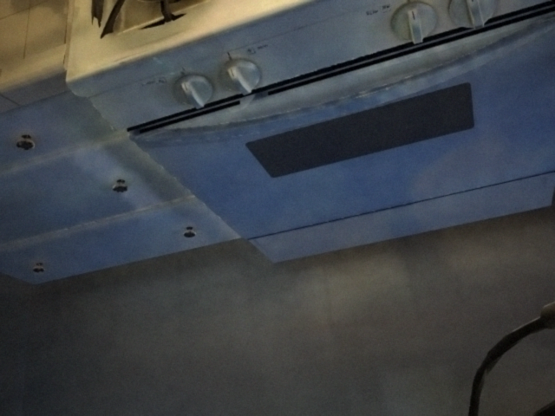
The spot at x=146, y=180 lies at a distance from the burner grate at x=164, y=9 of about 0.49 meters.
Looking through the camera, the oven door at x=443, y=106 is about 0.94 meters away.
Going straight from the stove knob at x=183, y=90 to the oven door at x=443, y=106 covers 0.43 meters.
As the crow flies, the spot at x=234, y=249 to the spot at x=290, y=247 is 0.27 meters.
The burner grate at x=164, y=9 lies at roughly 0.80 meters from the camera.
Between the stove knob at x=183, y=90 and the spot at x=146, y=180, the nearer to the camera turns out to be the stove knob at x=183, y=90.
